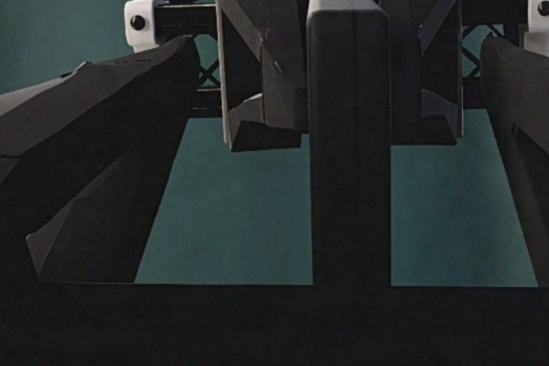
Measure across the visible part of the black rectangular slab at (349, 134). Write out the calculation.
True size ≈ 1.4 cm
Opposite edges: (309, 135), (390, 134)
Size in the image = √((390 − 309)² + (135 − 134)²) = 81 px
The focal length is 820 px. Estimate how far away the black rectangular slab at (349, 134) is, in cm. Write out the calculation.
Distance from the camera = focal length × true size ÷ size in the image = 820 × 1.4 ÷ 81 = 14.2 cm
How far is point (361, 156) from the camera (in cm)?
13.9
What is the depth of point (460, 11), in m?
0.28
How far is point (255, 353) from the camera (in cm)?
8.4
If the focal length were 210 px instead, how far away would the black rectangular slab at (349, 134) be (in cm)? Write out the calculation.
Distance from the camera = focal length × true size ÷ size in the image = 210 × 1.4 ÷ 81 = 3.6 cm
